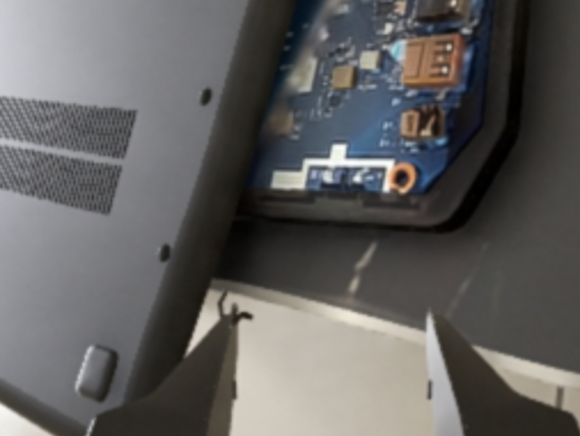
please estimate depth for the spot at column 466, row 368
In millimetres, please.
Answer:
106 millimetres from the camera.
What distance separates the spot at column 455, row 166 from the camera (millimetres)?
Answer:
It's about 219 millimetres away.
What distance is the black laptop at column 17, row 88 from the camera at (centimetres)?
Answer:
About 34 centimetres from the camera.
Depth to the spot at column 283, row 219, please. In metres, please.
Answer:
Estimated at 0.26 metres.
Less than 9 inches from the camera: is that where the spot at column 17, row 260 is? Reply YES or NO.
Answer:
NO
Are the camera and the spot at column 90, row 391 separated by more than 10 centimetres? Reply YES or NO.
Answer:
YES
